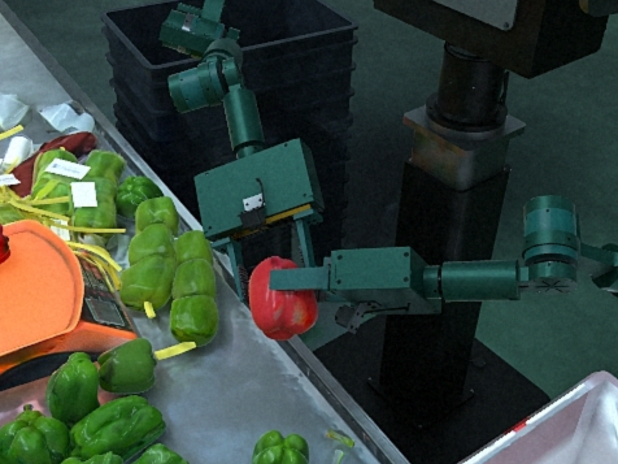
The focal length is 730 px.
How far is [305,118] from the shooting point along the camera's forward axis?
6.660 feet

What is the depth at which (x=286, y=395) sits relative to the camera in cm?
110.4

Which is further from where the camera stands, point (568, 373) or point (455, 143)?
point (568, 373)

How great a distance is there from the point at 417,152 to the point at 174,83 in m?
0.466

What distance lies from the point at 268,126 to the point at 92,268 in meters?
0.835

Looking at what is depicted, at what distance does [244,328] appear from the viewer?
121.2 cm

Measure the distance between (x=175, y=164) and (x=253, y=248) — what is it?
40.1cm

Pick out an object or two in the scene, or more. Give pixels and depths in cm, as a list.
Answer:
- red bell pepper (292, 308): 84.5 cm
- green peppers (187, 317): 113.7 cm
- orange weighing scale (11, 298): 111.1 cm

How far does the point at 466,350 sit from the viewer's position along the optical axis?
1.525 m

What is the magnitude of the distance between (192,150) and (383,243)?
0.979m

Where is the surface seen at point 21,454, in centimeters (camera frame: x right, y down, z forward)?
(-36.5, 28.2, 94.1)

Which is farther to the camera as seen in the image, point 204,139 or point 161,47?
point 161,47

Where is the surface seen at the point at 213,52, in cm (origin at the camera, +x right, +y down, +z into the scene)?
(-14.2, -26.6, 107.9)

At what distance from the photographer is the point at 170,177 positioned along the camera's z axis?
1.907m

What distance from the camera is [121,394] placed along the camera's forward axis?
3.611ft

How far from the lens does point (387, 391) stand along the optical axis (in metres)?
1.625

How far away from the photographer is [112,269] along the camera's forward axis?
1259 mm

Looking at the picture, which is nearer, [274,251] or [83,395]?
[83,395]
